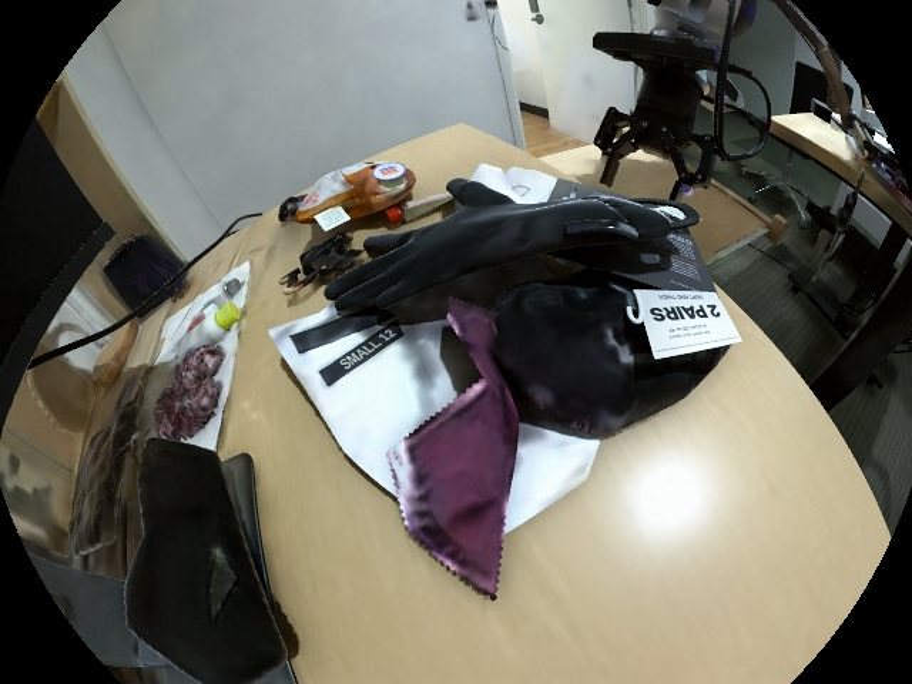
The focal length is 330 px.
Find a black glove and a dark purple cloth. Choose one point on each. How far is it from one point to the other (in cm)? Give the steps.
Black glove: at (562, 225), depth ≈ 15.4 cm
Dark purple cloth: at (432, 482), depth ≈ 13.7 cm
Difference across the image ≈ 13.7 cm
Depth difference = 15.4 − 13.7 = 1.7 cm
Distance = √(difference across the image² + depth difference²) = √(13.7² + 1.7²) = 13.8 cm
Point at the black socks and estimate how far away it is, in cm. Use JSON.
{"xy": [559, 371], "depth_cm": 14.4}
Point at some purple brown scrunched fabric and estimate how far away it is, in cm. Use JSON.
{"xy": [166, 419], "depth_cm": 20.9}
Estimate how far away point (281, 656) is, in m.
0.085
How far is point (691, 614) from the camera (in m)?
0.084
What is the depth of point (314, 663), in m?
0.104
